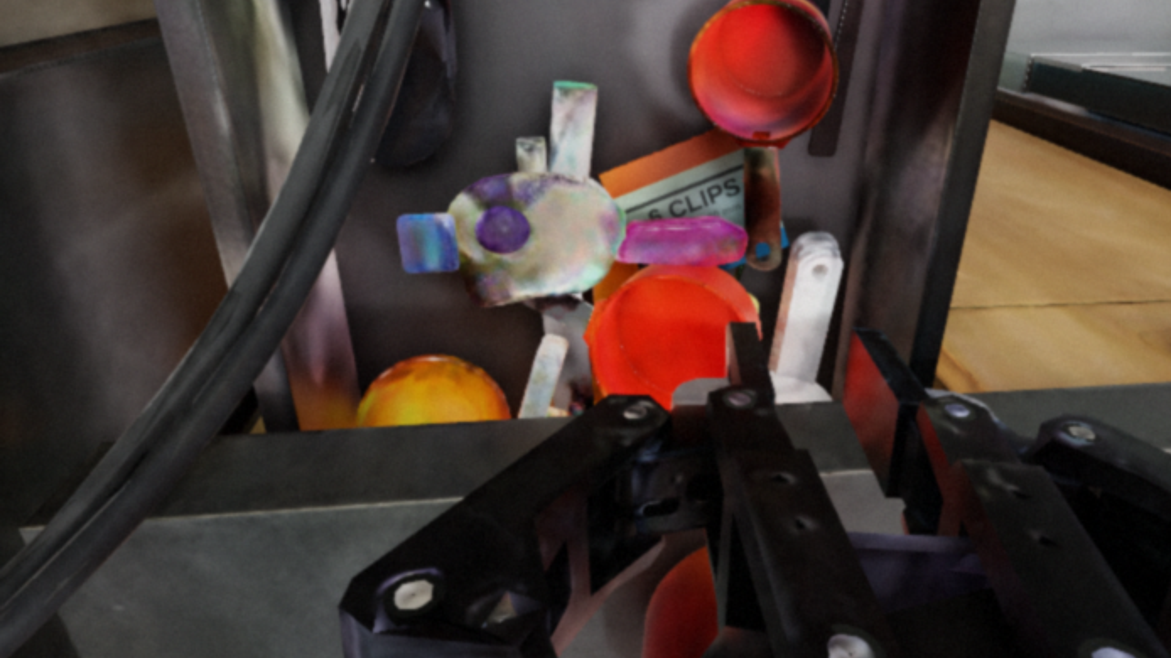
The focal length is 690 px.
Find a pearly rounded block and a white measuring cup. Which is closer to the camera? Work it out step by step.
Pearly rounded block: pixel (540, 242), depth: about 27.9 cm
White measuring cup: pixel (815, 265), depth: about 31.3 cm
Comparison: 27.9 < 31.3
Closer: pearly rounded block
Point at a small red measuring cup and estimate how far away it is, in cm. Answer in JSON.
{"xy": [760, 43], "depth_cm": 29.3}
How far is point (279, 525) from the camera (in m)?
0.209
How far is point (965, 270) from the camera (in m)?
0.448
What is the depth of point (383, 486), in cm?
21.8
